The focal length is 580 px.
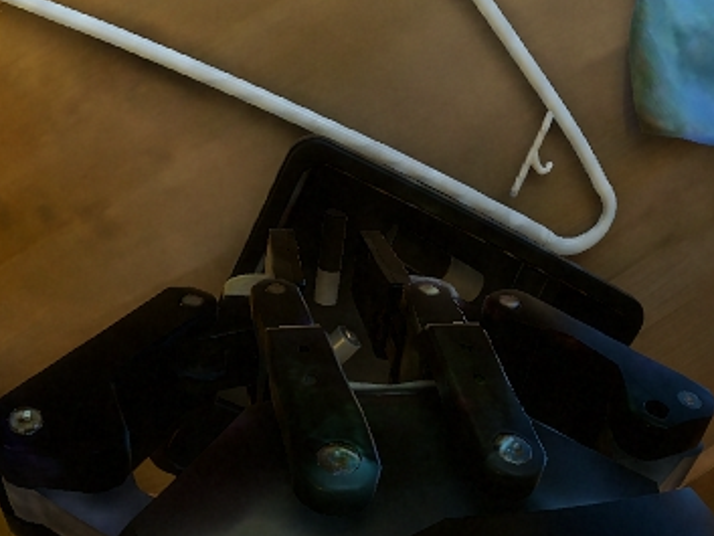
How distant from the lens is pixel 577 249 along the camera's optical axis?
0.272 m

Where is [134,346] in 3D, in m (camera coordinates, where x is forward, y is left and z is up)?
(0.098, 0.039, -0.015)

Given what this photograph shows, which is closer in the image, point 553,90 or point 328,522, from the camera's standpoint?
point 328,522

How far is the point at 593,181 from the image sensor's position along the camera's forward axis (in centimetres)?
26.0

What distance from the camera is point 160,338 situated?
103mm

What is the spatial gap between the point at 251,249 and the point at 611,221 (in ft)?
0.572

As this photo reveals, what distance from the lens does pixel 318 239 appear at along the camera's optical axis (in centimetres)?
26.4

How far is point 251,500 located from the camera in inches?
2.91

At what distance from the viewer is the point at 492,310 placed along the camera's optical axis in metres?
0.129

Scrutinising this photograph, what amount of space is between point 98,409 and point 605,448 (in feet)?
0.297

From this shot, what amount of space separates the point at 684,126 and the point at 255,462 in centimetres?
25.9

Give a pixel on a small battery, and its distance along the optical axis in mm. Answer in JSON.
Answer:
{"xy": [334, 245], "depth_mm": 255}

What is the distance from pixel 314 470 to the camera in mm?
72

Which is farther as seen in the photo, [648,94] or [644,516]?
[648,94]

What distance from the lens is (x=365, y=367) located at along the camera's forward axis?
0.293 metres

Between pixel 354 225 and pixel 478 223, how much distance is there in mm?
65

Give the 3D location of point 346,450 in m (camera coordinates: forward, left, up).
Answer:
(0.076, 0.001, -0.025)

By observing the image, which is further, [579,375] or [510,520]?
[579,375]
